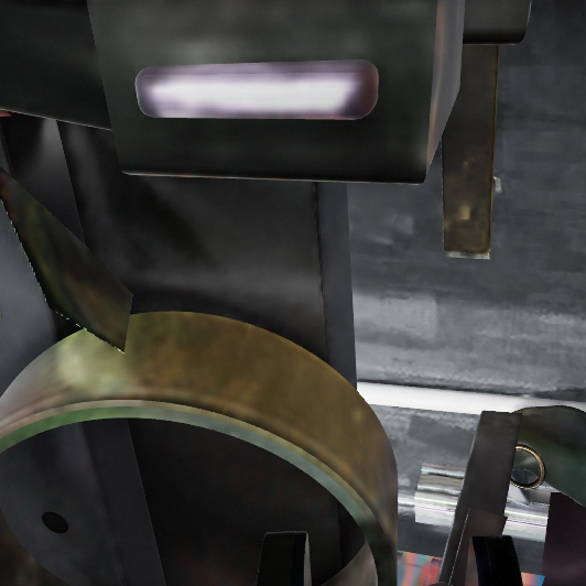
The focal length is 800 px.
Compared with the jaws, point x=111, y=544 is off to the left.
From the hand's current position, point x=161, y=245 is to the left.
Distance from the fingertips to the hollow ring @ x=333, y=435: 27 millimeters.
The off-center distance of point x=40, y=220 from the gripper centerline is 52 millimeters left.
